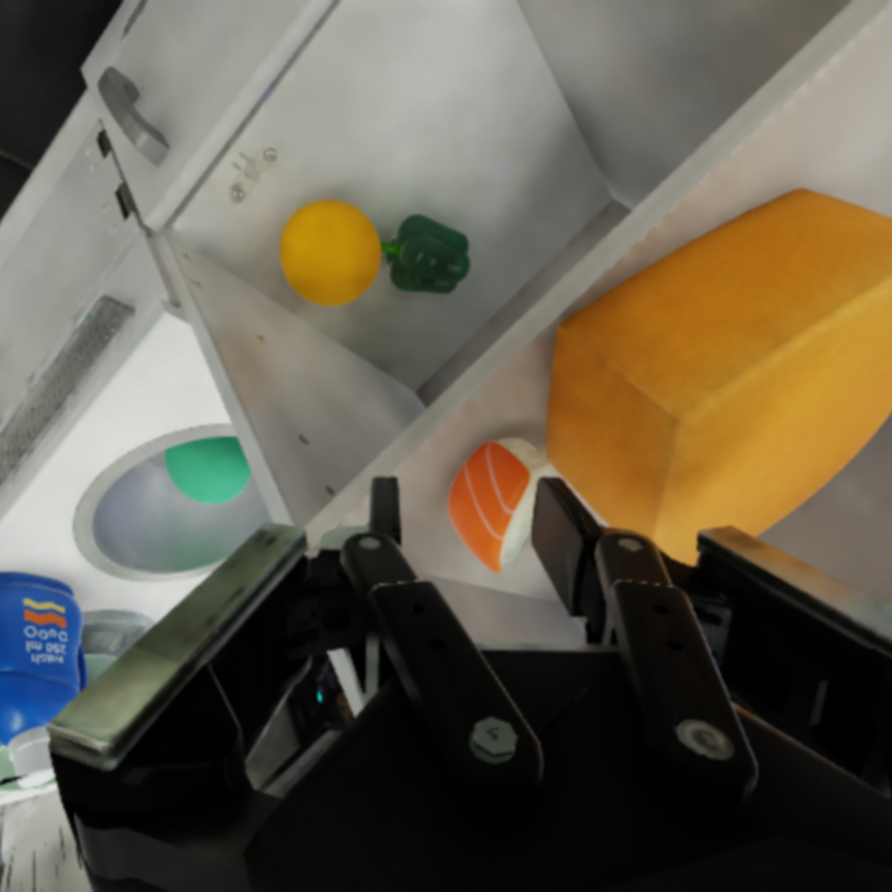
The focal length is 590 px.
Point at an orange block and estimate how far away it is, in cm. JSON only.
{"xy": [682, 445], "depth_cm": 16.0}
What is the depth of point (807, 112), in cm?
16.6
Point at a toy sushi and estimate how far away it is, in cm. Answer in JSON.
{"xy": [506, 480], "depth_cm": 20.1}
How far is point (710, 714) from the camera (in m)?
0.075
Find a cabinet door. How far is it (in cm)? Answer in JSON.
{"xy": [188, 101], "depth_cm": 36.6}
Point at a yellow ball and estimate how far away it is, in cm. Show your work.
Location: (335, 257)
Edge pixels: (292, 215), (366, 289)
Size in the image = sqrt((366 - 292)**2 + (289 - 215)**2) = 105 px
Real size ~ 6.3 cm
Distance from the camera = focal length * real size / size in the image = 590 * 6.3 / 105 = 35.4 cm
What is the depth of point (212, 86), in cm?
35.1
